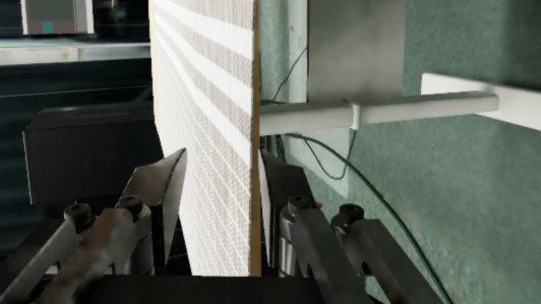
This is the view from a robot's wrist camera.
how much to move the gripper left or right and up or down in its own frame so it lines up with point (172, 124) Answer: Left 60 millimeters, down 71 millimeters
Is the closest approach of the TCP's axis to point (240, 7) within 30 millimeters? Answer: No
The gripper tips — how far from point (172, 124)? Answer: Approx. 261 millimeters
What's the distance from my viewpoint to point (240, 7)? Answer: Approx. 170 millimeters
